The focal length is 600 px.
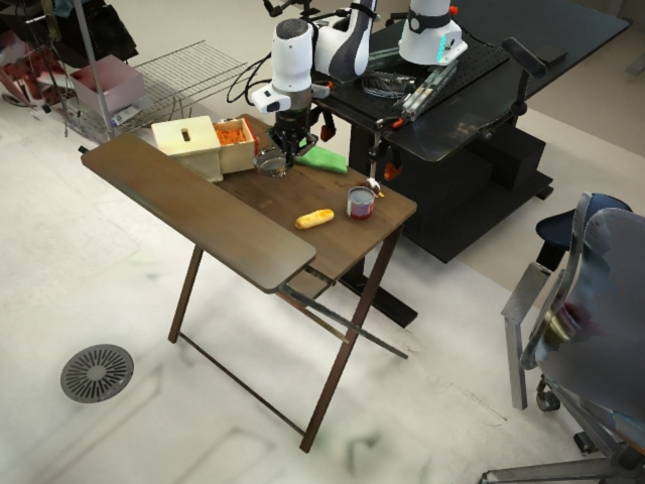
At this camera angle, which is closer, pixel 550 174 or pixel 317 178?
pixel 317 178

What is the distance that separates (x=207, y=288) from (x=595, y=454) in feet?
4.601

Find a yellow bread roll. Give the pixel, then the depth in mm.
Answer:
(306, 219), 1452 mm

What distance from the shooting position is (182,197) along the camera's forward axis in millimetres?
1334

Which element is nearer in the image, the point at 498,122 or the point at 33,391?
the point at 498,122

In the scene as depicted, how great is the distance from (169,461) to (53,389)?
1.544 feet

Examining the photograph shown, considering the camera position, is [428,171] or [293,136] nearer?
[293,136]

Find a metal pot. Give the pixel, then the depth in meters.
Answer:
(277, 166), 1.524 meters

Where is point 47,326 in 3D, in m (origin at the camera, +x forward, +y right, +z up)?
(2.101, -0.956, -0.293)

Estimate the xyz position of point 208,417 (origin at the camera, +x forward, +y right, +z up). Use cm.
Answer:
(186.5, -35.3, -54.3)

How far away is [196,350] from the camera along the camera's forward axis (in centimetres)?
204.7

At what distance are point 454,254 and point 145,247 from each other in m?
1.198

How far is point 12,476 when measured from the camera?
67.44 inches

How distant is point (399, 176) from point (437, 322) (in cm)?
57.9

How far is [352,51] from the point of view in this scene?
4.187 ft

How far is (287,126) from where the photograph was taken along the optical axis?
1379 mm

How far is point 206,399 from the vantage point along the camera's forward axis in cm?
191.1

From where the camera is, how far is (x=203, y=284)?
2263 millimetres

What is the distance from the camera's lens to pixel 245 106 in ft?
10.452
